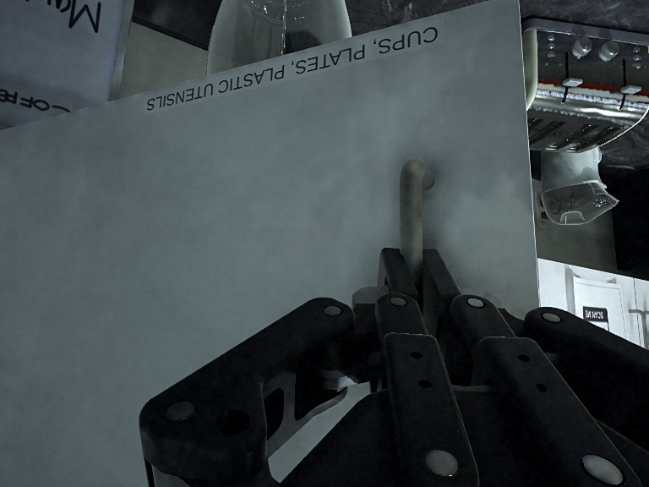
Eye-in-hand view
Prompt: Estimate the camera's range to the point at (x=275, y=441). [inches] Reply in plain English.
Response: From the viewpoint of this photo, the point at (x=275, y=441) is 4.2 inches away.

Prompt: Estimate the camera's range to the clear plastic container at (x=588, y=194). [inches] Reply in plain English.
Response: From the viewpoint of this photo, the clear plastic container at (x=588, y=194) is 48.3 inches away.

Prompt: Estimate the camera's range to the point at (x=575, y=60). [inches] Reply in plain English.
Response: From the viewpoint of this photo, the point at (x=575, y=60) is 34.2 inches away.

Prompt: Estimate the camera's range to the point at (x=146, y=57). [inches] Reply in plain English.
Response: From the viewpoint of this photo, the point at (x=146, y=57) is 30.4 inches away.

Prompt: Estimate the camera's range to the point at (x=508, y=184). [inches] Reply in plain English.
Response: From the viewpoint of this photo, the point at (x=508, y=184) is 7.0 inches away.

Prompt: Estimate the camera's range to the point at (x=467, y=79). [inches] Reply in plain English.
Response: From the viewpoint of this photo, the point at (x=467, y=79) is 7.6 inches away.

